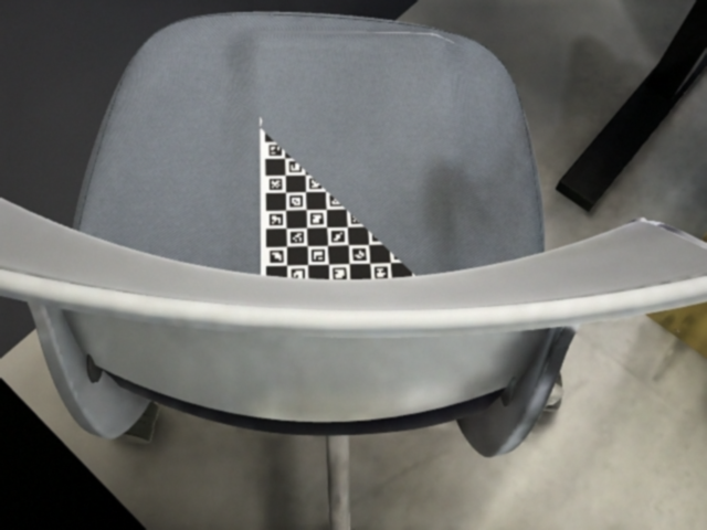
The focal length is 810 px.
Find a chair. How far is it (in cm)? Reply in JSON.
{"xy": [137, 281], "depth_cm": 39.3}
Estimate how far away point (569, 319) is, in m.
0.304
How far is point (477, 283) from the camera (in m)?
0.438
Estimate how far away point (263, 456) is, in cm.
114.2
